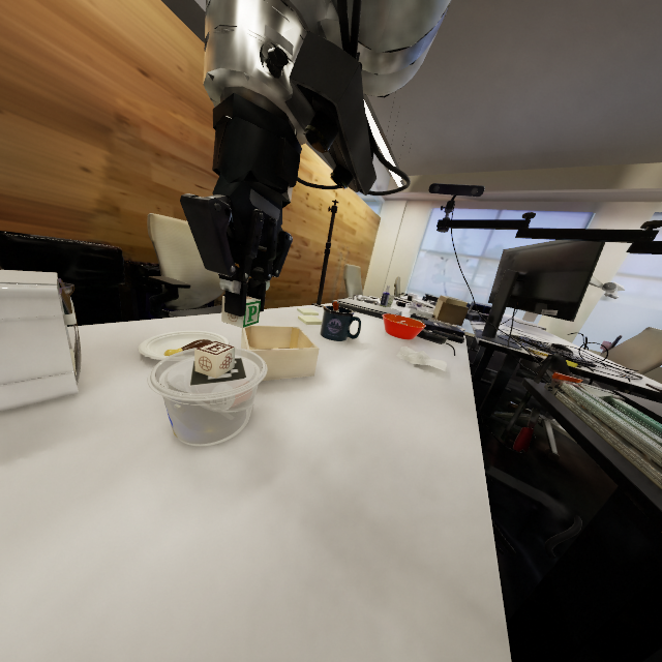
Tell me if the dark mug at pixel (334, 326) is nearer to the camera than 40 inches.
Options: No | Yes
Yes
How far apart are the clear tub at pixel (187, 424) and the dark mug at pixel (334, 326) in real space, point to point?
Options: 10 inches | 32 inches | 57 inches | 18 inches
18 inches
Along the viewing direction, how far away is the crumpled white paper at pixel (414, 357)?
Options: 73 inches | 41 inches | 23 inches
23 inches
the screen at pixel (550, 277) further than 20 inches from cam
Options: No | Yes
Yes
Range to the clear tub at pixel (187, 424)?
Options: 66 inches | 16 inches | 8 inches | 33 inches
8 inches
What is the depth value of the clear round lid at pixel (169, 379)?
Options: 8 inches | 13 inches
8 inches
